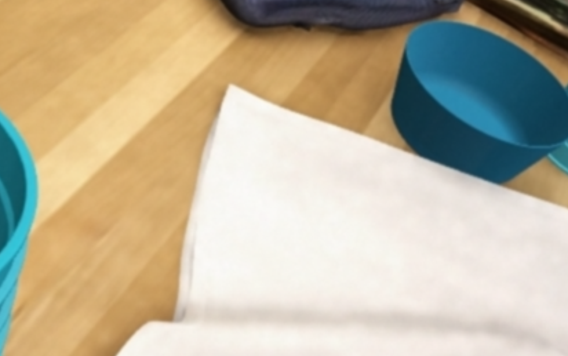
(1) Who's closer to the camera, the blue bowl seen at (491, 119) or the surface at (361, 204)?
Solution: The surface at (361, 204) sits closer.
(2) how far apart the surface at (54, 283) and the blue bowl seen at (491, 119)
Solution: roughly 34 cm
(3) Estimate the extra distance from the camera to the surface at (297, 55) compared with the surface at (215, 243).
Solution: I'd say 14 cm.
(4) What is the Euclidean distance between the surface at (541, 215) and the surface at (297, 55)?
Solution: Best guess: 19 cm.
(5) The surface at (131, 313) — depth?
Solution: I'd estimate 40 cm.
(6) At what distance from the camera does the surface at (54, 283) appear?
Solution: The camera is 39 cm from the surface at (54, 283).
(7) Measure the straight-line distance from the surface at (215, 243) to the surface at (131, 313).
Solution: It comes to 6 cm.
